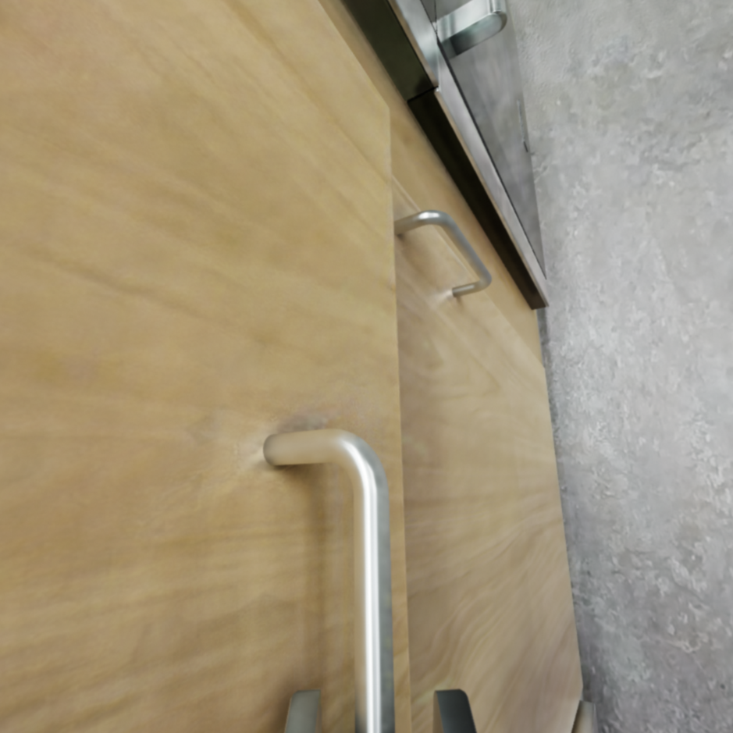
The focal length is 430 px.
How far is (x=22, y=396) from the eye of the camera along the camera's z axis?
0.066m

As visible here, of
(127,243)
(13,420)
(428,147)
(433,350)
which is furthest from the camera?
(428,147)

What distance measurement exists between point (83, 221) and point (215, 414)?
0.045m

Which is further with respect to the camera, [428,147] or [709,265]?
[709,265]

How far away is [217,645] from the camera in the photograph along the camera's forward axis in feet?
0.290

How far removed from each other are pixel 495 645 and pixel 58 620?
12.51 inches

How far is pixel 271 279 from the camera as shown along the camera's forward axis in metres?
0.120

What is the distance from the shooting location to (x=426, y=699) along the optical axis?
0.208 metres

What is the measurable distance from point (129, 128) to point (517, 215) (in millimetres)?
511

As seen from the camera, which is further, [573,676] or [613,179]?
[613,179]

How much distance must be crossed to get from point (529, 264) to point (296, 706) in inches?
22.03

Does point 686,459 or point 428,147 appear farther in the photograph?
point 686,459

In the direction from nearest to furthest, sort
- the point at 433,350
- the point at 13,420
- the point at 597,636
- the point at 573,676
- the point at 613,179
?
the point at 13,420
the point at 433,350
the point at 573,676
the point at 597,636
the point at 613,179

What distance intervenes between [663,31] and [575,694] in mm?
1139

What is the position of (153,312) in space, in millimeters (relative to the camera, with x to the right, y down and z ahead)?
(-43, -11, 88)

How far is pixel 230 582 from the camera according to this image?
9.4cm

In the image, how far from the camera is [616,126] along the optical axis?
84.5 cm

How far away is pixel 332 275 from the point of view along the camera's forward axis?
0.487 feet

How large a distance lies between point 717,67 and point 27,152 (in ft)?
3.603

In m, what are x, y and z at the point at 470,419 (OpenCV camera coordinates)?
(0.079, 0.041, 0.330)

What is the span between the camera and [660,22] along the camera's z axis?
0.846 metres

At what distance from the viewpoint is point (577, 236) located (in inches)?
32.92

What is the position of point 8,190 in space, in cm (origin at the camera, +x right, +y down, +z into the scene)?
(-5.7, -2.8, 6.9)
